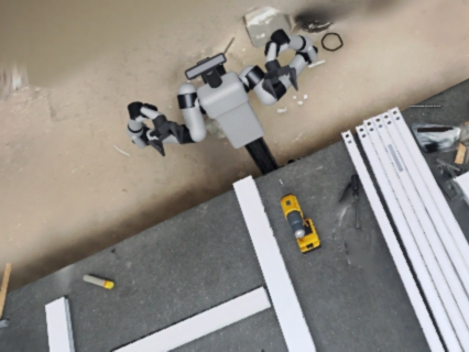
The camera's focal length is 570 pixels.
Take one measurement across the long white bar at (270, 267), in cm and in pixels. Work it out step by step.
True span ≈ 8.9 cm
Endpoints: (262, 271), (283, 263)
Span in the image = √((283 - 262)² + (271 - 263)²) = 22 px
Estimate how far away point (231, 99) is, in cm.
243.5
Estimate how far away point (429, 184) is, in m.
2.099
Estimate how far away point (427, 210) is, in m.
2.042
